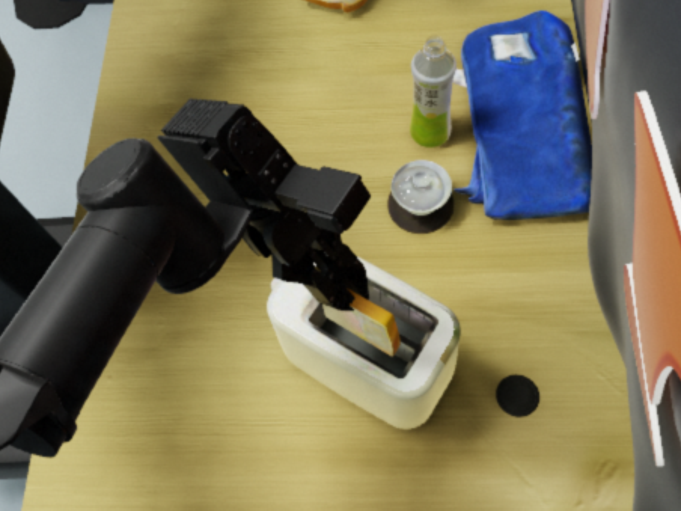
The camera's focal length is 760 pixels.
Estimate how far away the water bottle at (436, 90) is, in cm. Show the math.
Actual size ≈ 5.5 cm
Endpoints: (412, 90), (451, 91)
Size in pixels = √((451 − 412)² + (91 − 90)²) = 39 px
Distance = focal length × actual size / size in pixels = 760 × 5.5 / 39 = 107.2 cm
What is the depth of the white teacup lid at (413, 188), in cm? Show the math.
Actual size ≈ 7.4 cm
Endpoints: (395, 188), (445, 188)
Size in pixels = 445 − 395 = 50 px
Distance = focal length × actual size / size in pixels = 760 × 7.4 / 50 = 112.5 cm
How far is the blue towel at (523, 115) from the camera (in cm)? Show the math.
Actual size ≈ 17.1 cm
Endpoints: (471, 116), (585, 114)
Size in pixels = √((585 − 471)² + (116 − 114)²) = 114 px
Distance = focal length × actual size / size in pixels = 760 × 17.1 / 114 = 114.0 cm
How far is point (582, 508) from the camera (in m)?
0.95
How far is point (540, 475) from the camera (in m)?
0.97
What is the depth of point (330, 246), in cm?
77.1
